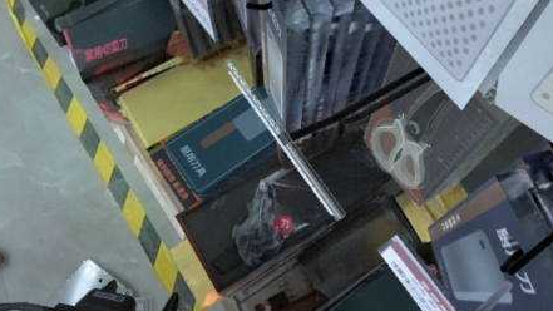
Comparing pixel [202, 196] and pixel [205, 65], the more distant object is pixel [205, 65].
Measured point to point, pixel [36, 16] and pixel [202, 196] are 793 millimetres apart.
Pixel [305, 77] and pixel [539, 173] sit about 219 millimetres from each other.
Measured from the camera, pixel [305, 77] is 434 millimetres away.
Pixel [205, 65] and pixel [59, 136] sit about 442 millimetres from each other.
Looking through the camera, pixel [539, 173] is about 323 millimetres away.
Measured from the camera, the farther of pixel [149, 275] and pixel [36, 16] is pixel [36, 16].
